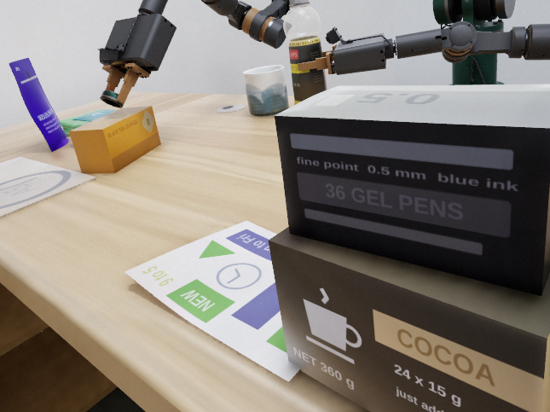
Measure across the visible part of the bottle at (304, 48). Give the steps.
Real size ≈ 6.2 cm
Endpoints: (289, 51), (321, 46)
Size in pixels = sqrt((321 - 289)^2 + (51 - 46)^2) = 32 px
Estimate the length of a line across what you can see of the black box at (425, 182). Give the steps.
Real size ≈ 10.1 cm
Endpoints: (425, 85), (425, 267)
Size in pixels = 267 - 85 = 182 px
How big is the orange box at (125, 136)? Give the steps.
Real size ≈ 16.1 cm
Endpoints: (77, 158), (155, 124)
Size in pixels = sqrt((155 - 77)^2 + (158 - 124)^2) = 85 px
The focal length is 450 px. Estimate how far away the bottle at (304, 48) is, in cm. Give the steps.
Depth = focal length * real size / size in pixels = 450 * 6.2 / 32 = 87.2 cm
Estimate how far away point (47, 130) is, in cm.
96.8
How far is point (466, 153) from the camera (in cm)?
19.2
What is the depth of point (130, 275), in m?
0.420
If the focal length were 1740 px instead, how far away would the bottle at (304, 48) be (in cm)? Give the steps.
Depth = focal length * real size / size in pixels = 1740 * 6.2 / 32 = 337.1 cm
